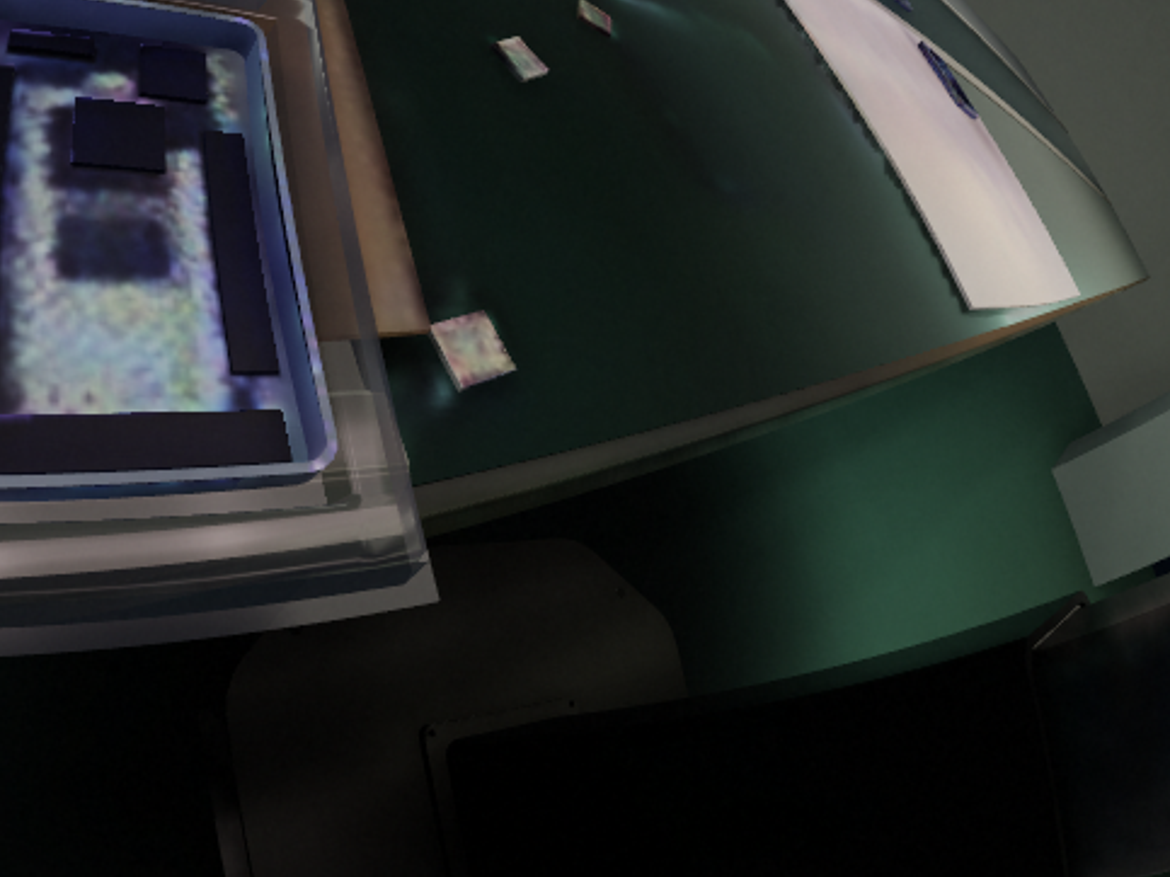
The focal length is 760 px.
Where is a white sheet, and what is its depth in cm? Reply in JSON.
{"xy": [924, 158], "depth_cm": 50.0}
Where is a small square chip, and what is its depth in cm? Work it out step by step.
Pixel: (475, 340)
Edges: (453, 317), (487, 380)
Size in the image = √((487 − 453)² + (380 − 317)²) = 72 px
Physical size ≈ 1.7 cm
Distance = focal length × physical size / size in the image = 760 × 1.7 / 72 = 17.9 cm
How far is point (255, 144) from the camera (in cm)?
14.3
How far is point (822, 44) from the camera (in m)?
0.481
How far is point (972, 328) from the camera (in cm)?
40.7
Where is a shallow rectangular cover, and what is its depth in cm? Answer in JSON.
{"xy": [148, 226], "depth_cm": 12.3}
